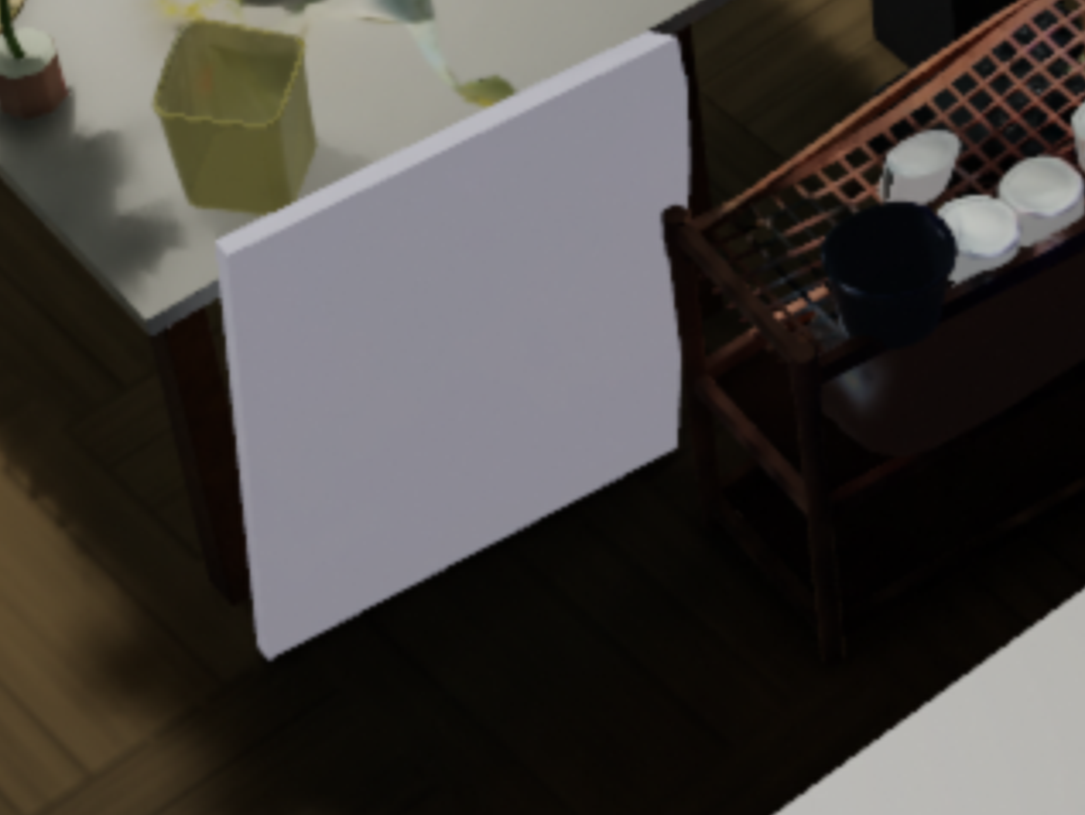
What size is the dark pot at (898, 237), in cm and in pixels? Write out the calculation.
True size ≈ 10.5 cm
Opposite edges: (889, 202), (889, 349)
Size in the image = 349 − 202 = 147 px
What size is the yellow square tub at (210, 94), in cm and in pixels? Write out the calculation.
True size ≈ 13.0 cm
Opposite edges: (223, 212), (246, 27)
Size in the image = √((246 − 223)² + (212 − 27)²) = 186 px
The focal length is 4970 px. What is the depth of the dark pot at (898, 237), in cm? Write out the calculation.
Depth = focal length × true size / size in the image = 4970 × 10.5 / 147 = 355.0 cm
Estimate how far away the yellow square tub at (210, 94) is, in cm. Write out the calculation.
Depth = focal length × true size / size in the image = 4970 × 13.0 / 186 = 347.4 cm
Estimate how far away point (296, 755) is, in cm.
368.5
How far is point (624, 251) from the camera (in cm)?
356.9
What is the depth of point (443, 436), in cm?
362.9
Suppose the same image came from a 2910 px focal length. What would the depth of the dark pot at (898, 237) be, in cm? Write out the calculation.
Depth = focal length × true size / size in the image = 2910 × 10.5 / 147 = 207.9 cm
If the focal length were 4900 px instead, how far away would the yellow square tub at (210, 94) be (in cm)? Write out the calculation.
Depth = focal length × true size / size in the image = 4900 × 13.0 / 186 = 342.5 cm
